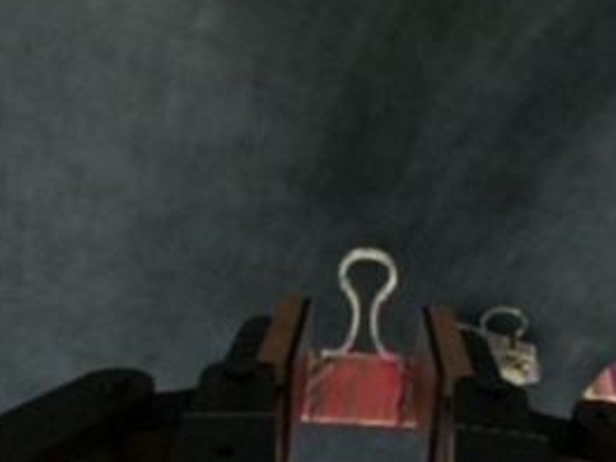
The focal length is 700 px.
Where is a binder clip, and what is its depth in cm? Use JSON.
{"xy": [372, 402], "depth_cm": 15.4}
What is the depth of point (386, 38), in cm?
14.5
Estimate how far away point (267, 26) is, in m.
0.144
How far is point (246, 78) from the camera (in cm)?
15.0
